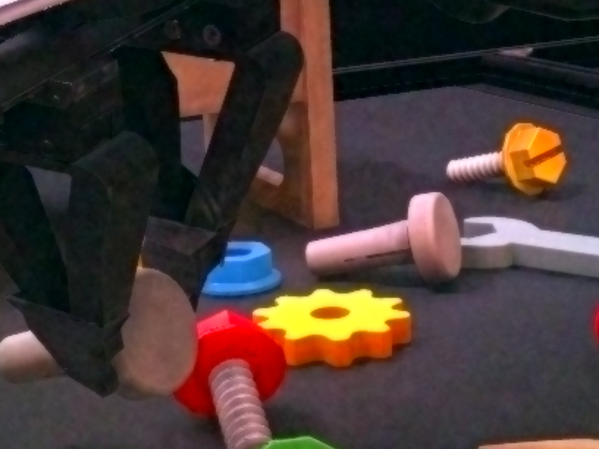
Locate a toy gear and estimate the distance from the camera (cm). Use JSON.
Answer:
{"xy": [345, 322], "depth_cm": 45.7}

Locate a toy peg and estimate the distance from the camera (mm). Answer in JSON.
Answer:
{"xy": [427, 225], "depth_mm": 506}

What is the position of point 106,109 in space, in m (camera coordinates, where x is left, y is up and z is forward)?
(0.040, 0.024, 0.291)

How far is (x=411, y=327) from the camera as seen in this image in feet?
1.57

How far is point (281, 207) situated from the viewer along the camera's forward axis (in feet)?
2.08

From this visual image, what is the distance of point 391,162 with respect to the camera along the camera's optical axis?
73.6cm

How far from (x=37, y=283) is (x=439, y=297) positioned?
0.22 m

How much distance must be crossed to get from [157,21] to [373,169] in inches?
16.35

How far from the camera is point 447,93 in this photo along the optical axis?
934 millimetres

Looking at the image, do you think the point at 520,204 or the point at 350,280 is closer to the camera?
the point at 350,280

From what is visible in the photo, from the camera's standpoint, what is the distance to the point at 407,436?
0.39 meters

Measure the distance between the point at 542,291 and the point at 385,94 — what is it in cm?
44.6

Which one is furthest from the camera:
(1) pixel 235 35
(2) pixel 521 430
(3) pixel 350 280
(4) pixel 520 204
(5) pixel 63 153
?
(4) pixel 520 204

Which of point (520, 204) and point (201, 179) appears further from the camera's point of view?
point (520, 204)

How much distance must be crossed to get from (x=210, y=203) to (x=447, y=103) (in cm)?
55.7

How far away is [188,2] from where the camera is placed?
1.060 feet

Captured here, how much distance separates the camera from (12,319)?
51.1 centimetres

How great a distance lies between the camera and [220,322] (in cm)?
39.8

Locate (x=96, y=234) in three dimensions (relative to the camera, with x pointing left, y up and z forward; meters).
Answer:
(0.043, -0.002, 0.292)
